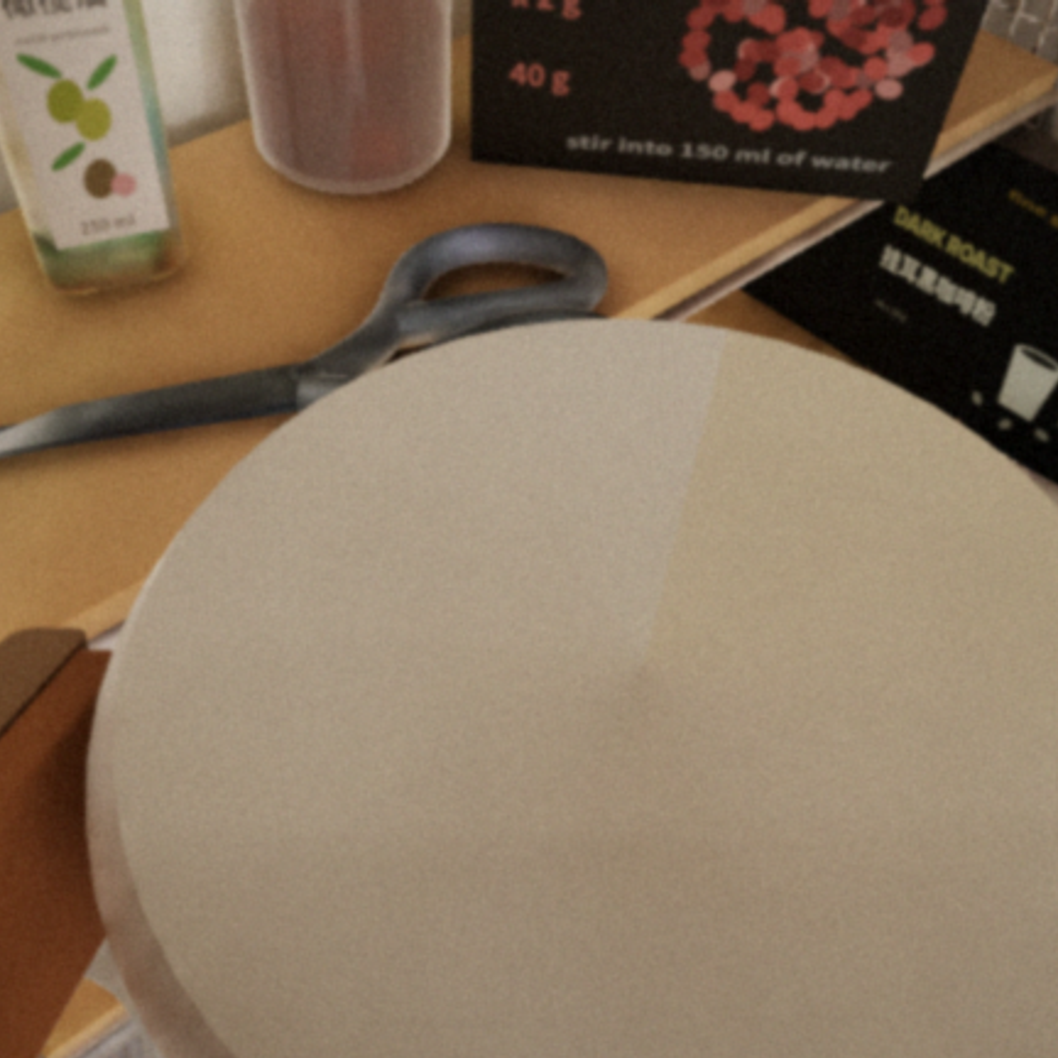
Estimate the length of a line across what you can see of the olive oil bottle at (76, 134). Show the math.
Physical span: about 4.1 cm
Endpoints: (2, 150), (163, 117)
Apparent span = sqrt((163 - 2)^2 + (150 - 117)^2) = 164 px
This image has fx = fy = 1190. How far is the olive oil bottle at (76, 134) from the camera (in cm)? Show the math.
Distance from the camera = focal length * physical span / apparent span = 1190 * 4.1 / 164 = 29.8 cm
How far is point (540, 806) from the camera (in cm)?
5.0
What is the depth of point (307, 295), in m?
0.350
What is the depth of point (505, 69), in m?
0.370
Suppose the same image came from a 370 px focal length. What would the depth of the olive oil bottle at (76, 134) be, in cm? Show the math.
Distance from the camera = focal length * physical span / apparent span = 370 * 4.1 / 164 = 9.2 cm
